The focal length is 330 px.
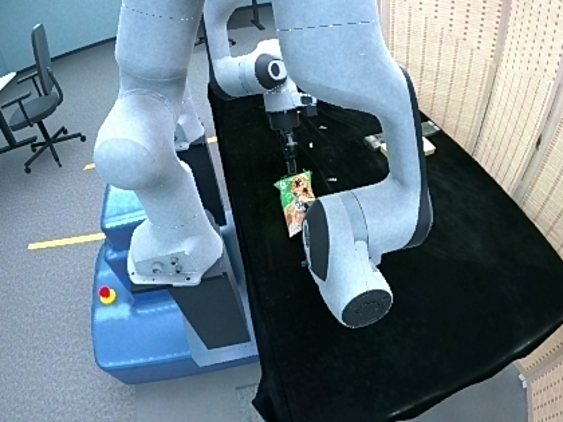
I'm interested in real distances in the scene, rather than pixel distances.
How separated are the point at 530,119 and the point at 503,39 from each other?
0.43 m

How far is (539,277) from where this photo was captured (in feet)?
1.93

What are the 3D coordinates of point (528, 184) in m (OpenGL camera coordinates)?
(0.776, 0.055, -0.834)

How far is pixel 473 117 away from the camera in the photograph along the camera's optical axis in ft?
4.13

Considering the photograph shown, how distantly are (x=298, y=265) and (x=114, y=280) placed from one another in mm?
795

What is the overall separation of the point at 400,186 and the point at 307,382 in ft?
1.17

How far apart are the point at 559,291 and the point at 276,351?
637mm

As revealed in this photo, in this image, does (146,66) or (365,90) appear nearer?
(365,90)

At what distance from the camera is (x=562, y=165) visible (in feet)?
2.29

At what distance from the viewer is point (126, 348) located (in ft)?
3.20

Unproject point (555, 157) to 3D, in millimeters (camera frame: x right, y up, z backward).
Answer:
(791, 119, -713)

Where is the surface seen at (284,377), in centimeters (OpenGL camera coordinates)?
(1.1, -28.9, -52.7)

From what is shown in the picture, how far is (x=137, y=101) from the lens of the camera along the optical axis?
1.394 ft

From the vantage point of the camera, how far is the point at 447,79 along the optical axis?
1.20 meters

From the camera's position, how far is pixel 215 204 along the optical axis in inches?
48.17

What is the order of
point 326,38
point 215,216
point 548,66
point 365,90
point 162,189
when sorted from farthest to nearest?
point 215,216
point 548,66
point 162,189
point 365,90
point 326,38

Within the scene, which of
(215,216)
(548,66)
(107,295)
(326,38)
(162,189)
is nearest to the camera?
(326,38)

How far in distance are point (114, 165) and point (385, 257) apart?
553 millimetres

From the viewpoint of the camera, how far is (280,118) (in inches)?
31.14

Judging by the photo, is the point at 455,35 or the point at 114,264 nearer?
the point at 114,264

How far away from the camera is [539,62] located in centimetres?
71.6

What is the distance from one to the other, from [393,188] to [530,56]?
87.4 cm

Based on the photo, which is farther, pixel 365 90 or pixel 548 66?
pixel 548 66
